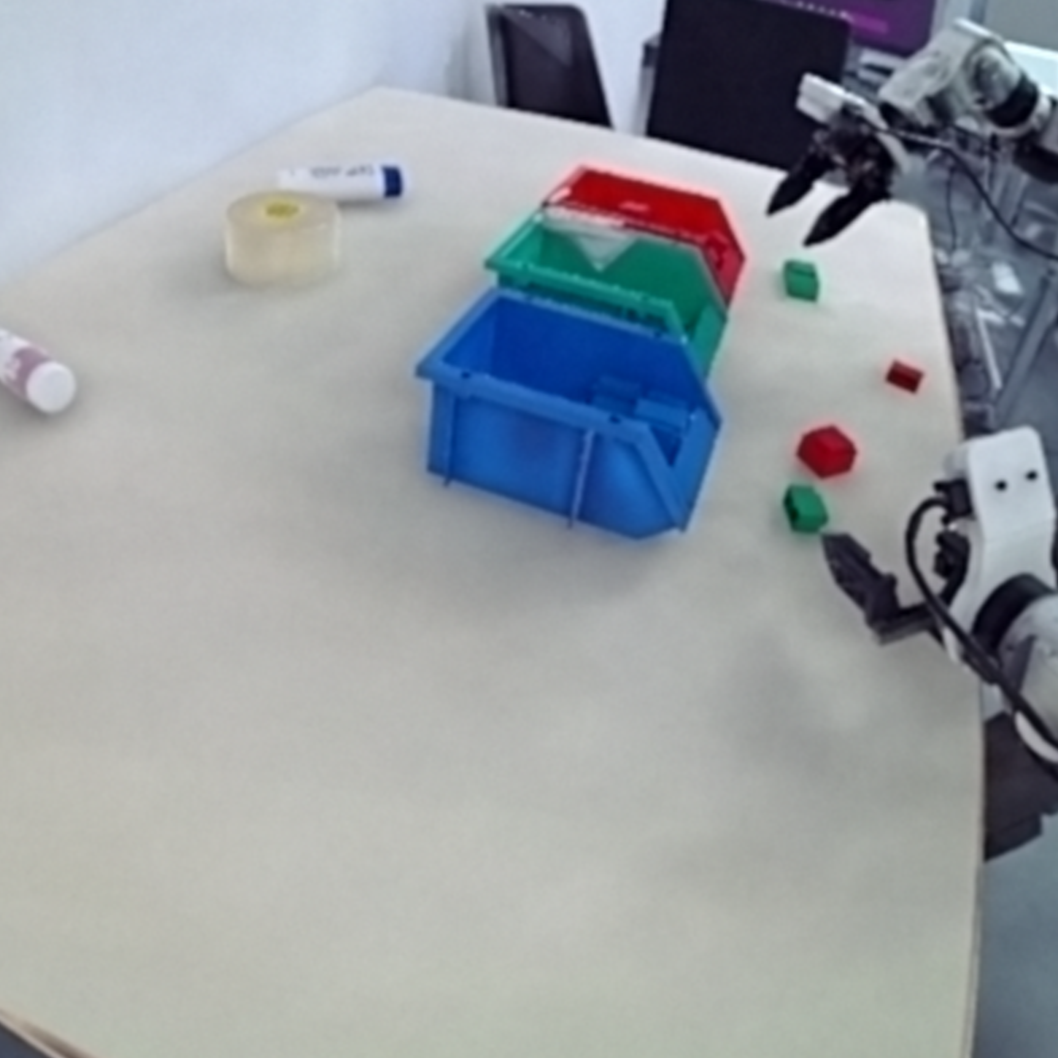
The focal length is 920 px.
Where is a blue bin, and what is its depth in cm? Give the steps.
Location: (489, 411)
Edge pixels: (414, 372), (712, 457)
Size in the image = √((712 − 414)² + (457 − 372)²) = 310 px
Physical size ≈ 19.2 cm
Depth = focal length × physical size ÷ size in the image = 920 × 19.2 ÷ 310 = 57.0 cm
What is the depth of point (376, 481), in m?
0.565
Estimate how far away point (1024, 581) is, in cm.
36.6
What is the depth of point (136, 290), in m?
0.751
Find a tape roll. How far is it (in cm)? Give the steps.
Location: (257, 244)
Edge pixels: (227, 238), (336, 238)
Size in the image = 336 − 227 = 109 px
Physical size ≈ 9.4 cm
Depth = focal length × physical size ÷ size in the image = 920 × 9.4 ÷ 109 = 79.3 cm
